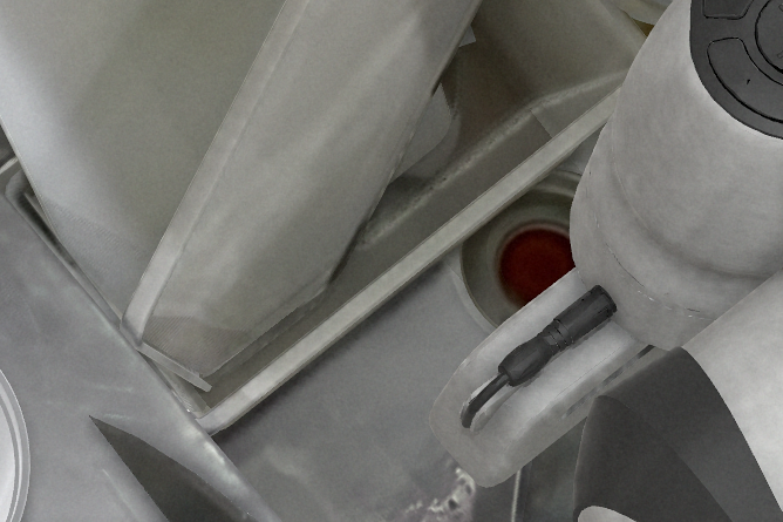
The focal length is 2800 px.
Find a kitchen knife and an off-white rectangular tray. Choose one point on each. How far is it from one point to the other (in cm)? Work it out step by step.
Kitchen knife: at (185, 500), depth ~ 135.1 cm
Off-white rectangular tray: at (201, 277), depth ~ 146.2 cm
Offset in the image plane ~ 10.6 cm
Depth offset = 146.2 - 135.1 = 11.1 cm
Total distance = sqrt(offset in the image plane**2 + depth offset**2) = sqrt(10.6**2 + 11.1**2) = 15.3 cm
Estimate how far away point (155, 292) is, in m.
1.39
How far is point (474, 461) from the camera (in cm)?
100.0
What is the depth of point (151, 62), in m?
1.44
